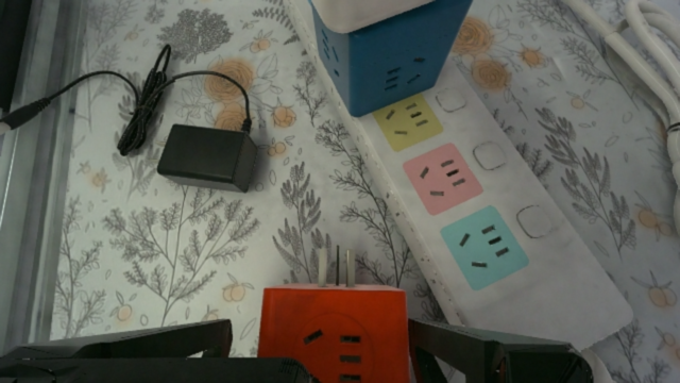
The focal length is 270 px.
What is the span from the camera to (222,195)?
18.4 centimetres

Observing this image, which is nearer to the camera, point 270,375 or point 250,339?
point 270,375

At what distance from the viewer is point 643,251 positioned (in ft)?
0.54

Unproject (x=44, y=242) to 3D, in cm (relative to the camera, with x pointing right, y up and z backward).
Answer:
(-21.8, -3.7, -19.7)

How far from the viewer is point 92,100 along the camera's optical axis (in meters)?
0.21

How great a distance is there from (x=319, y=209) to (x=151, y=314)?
120 mm

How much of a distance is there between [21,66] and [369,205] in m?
0.30

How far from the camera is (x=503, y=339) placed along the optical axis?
0.227ft

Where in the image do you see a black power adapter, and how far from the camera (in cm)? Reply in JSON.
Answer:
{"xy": [182, 149], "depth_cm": 16.5}

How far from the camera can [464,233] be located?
14.1 cm

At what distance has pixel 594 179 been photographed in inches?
7.03

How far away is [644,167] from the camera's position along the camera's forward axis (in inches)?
7.08

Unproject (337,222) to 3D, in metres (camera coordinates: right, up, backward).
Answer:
(-0.002, -0.021, -0.175)

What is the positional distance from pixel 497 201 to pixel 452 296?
0.187ft

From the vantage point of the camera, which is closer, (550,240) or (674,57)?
(550,240)

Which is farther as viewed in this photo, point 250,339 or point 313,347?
point 250,339

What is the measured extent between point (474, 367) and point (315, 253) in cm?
11.1

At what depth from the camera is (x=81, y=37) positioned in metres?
0.26
